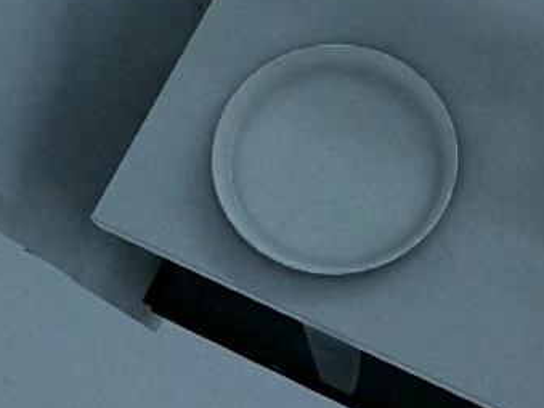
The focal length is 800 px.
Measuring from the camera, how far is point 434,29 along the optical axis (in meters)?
0.655

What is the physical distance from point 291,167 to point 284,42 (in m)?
0.112

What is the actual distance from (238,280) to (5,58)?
0.942 ft

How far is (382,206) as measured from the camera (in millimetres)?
609

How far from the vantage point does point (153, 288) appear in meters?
1.297

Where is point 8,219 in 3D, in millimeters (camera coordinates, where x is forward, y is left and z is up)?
(805, 264, -15)

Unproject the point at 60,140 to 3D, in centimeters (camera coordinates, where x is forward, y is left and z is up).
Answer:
(83.8, 22.1, 6.6)

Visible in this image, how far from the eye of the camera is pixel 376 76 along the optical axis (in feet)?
2.106

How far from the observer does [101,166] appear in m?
0.956

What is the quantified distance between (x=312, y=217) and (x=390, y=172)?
7.0 cm

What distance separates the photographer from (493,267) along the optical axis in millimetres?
591

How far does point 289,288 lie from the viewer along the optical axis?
60.0cm

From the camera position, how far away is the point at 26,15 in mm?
696

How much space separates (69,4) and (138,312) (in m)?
0.660

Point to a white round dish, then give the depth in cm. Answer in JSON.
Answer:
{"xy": [329, 185], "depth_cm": 61.7}
